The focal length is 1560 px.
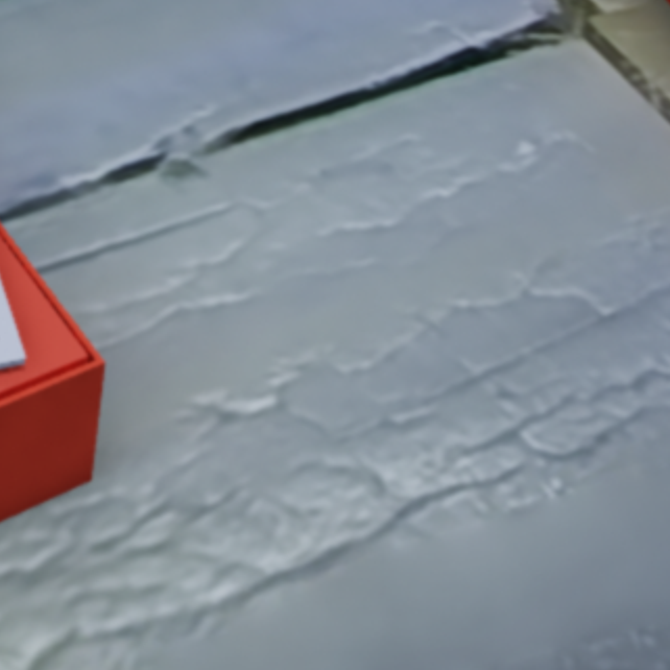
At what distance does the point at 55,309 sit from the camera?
0.37 meters

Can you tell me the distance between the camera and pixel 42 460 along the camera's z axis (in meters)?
0.38

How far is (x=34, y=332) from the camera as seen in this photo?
1.183 ft

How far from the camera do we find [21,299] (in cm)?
36.6
